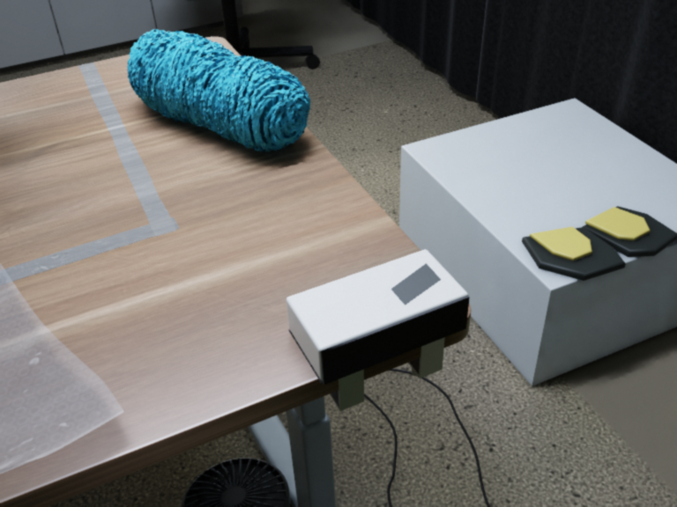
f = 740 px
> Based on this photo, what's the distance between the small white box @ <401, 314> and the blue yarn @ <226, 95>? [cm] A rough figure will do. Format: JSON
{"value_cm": 38}
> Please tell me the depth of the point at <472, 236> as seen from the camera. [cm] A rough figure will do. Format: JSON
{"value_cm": 174}
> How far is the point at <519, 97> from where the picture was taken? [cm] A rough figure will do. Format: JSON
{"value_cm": 246}
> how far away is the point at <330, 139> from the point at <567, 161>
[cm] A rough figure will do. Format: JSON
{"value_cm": 95}
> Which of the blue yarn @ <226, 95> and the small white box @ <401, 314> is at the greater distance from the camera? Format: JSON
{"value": "blue yarn"}
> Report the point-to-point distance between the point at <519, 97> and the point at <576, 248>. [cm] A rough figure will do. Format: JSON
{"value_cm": 105}
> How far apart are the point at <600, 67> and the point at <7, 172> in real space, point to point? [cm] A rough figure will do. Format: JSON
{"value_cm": 169}
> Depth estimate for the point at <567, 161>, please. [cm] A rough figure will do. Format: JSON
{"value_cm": 187}
